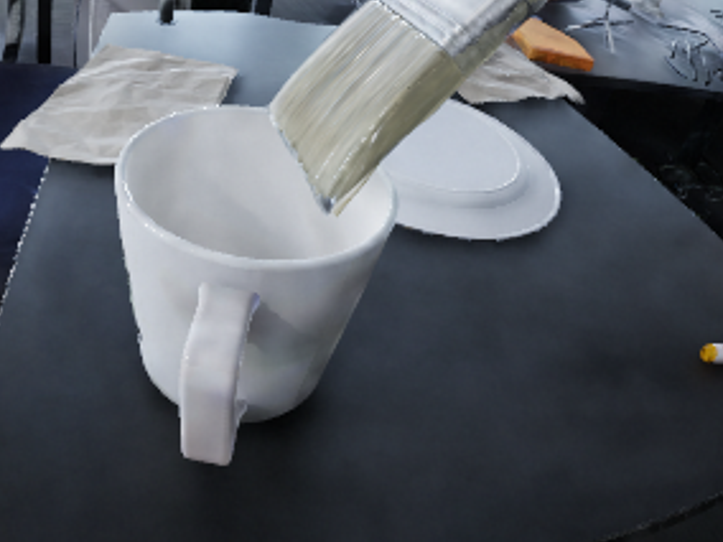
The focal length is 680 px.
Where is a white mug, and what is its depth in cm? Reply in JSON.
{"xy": [230, 288], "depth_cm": 19.1}
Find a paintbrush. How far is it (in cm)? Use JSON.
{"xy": [408, 72], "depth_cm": 16.8}
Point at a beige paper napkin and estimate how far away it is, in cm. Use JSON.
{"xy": [118, 80], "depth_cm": 42.2}
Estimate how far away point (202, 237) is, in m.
0.276
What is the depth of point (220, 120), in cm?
24.9
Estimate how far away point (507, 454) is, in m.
0.270
